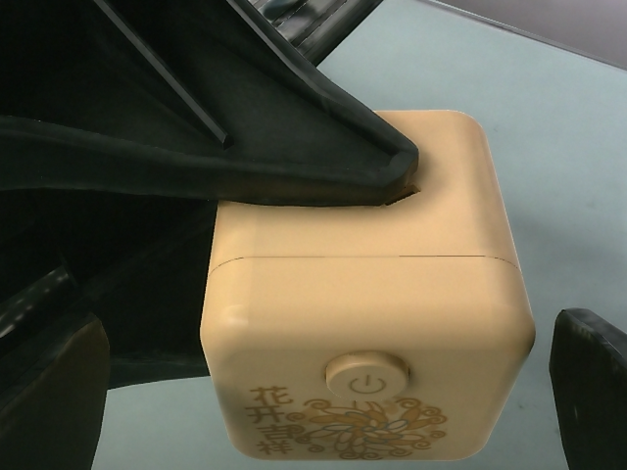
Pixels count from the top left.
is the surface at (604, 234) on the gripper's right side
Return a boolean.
True
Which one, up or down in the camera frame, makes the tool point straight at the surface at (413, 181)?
Up
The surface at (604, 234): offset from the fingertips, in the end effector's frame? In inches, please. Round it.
7 in to the right, 2 in down and 12 in forward
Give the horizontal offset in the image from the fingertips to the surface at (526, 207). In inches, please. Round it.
6 in to the right
